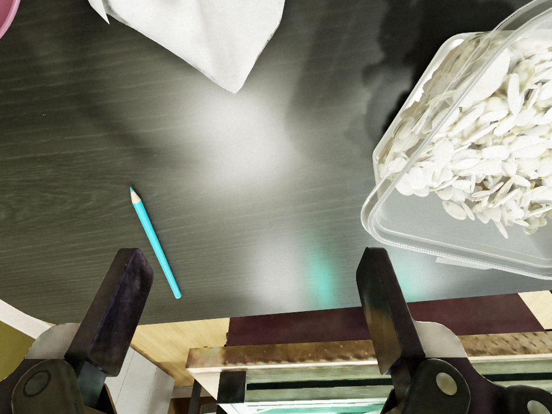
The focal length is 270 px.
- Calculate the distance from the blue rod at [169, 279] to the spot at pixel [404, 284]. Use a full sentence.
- The real-world distance between the blue rod at [169, 279] and the spot at pixel [404, 284] is approximately 28.2 cm.
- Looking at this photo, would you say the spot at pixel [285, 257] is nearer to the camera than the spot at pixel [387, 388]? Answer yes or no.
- yes
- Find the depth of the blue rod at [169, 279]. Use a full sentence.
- The scene depth at the blue rod at [169, 279] is 30.9 cm.
